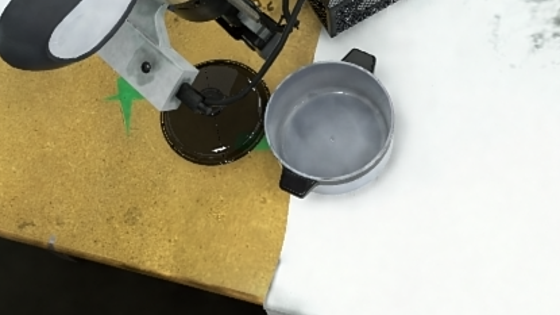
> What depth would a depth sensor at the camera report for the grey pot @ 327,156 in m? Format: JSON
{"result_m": 0.77}
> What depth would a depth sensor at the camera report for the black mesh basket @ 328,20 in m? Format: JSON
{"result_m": 0.78}
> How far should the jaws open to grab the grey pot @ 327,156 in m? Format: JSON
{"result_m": 0.12}
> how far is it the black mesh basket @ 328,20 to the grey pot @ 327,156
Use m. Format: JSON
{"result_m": 0.14}
